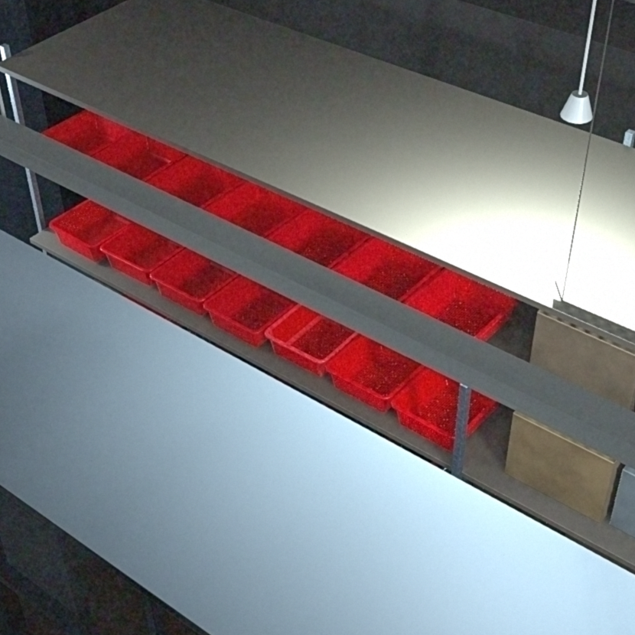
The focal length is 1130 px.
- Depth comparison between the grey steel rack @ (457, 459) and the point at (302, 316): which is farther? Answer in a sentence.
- The point at (302, 316) is deeper.
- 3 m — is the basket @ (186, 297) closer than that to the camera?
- nope
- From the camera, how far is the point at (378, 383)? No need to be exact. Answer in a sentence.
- I'd estimate 4.1 m.
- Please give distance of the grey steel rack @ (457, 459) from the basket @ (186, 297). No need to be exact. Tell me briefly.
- Around 1.3 m.
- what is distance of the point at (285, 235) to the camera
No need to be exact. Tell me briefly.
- Estimated at 4.0 m.
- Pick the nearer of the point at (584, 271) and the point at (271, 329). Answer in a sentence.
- The point at (584, 271) is nearer.
